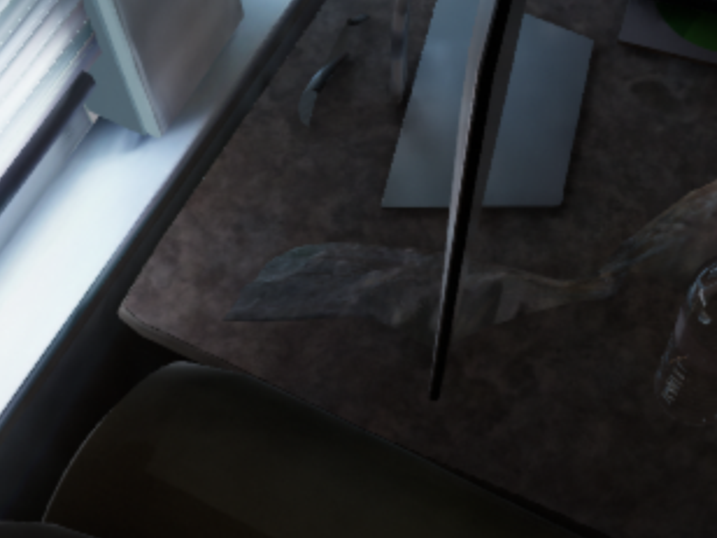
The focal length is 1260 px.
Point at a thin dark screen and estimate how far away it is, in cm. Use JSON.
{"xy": [513, 108], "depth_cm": 104.7}
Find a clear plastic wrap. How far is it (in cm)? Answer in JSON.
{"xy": [413, 292], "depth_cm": 94.1}
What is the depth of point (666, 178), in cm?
102.8
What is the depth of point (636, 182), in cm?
102.6
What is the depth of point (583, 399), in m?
0.95
